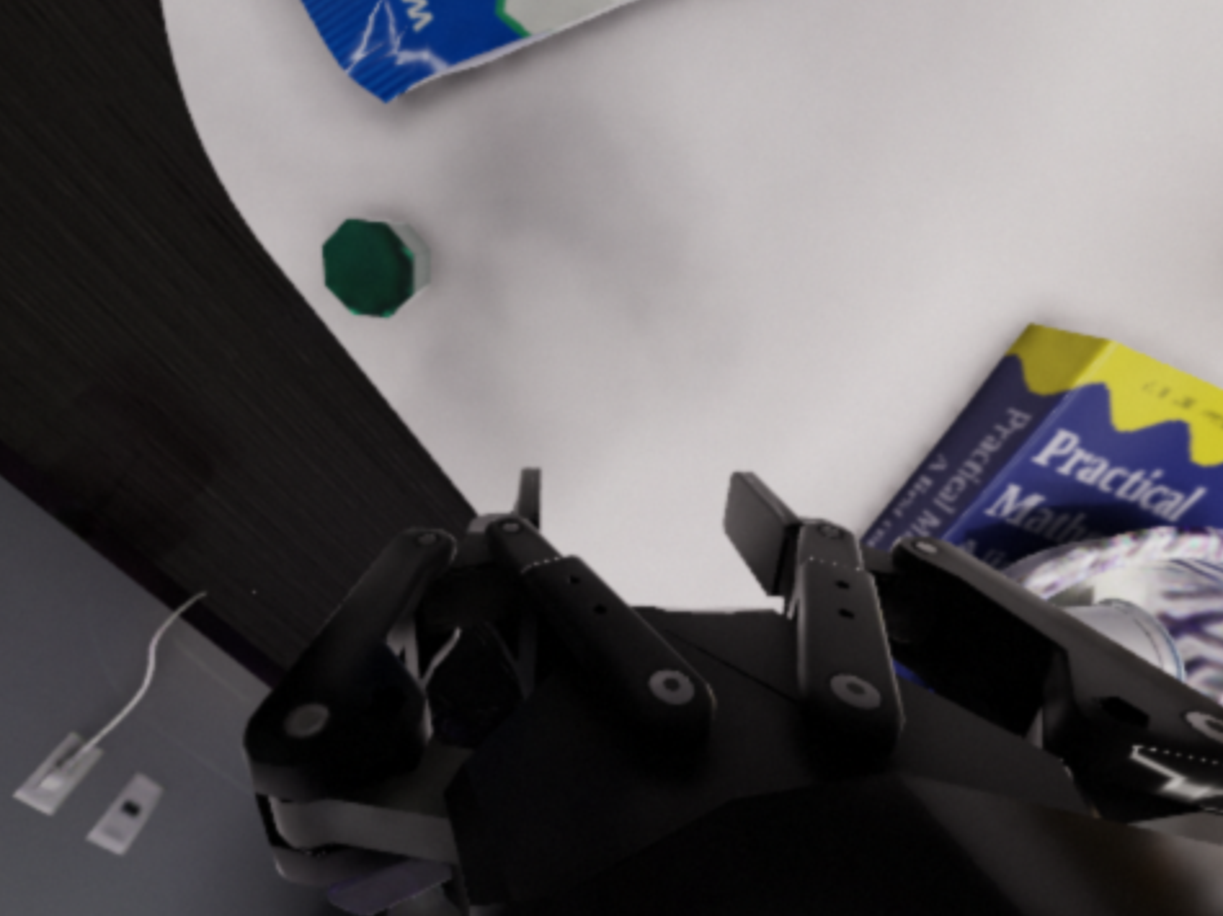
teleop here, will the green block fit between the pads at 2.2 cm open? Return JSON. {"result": false}
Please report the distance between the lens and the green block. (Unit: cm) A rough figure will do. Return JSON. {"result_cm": 21}
